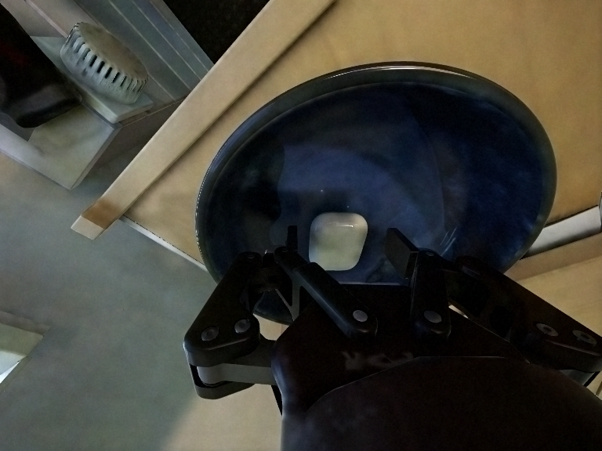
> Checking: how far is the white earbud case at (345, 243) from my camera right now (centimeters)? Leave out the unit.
16.2
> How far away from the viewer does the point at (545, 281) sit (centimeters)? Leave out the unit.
18.7
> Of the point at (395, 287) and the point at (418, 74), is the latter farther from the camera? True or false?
False
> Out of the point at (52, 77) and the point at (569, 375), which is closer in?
point at (569, 375)
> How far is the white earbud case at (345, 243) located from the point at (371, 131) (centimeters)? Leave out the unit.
7.9
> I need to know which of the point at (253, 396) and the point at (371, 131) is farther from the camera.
point at (253, 396)
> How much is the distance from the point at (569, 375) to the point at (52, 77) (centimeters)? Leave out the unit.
36.5
